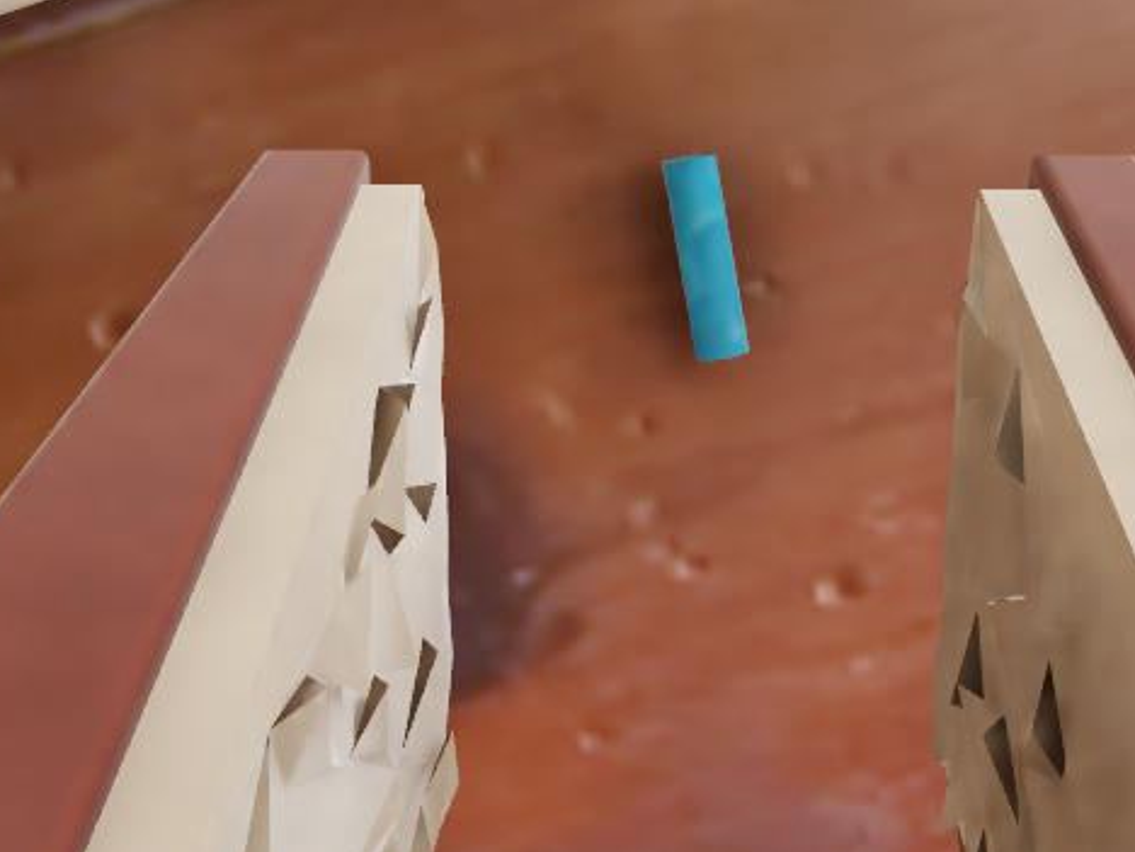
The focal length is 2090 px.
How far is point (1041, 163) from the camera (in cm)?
6.9
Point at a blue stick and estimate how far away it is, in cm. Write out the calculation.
Location: (697, 205)
Edges: (688, 155), (723, 359)
Size in the image = sqrt((723 - 688)^2 + (359 - 155)^2) = 207 px
True size: about 1.5 cm
Depth = focal length * true size / size in the image = 2090 * 1.5 / 207 = 15.1 cm
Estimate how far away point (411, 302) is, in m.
0.065
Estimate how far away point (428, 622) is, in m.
0.069
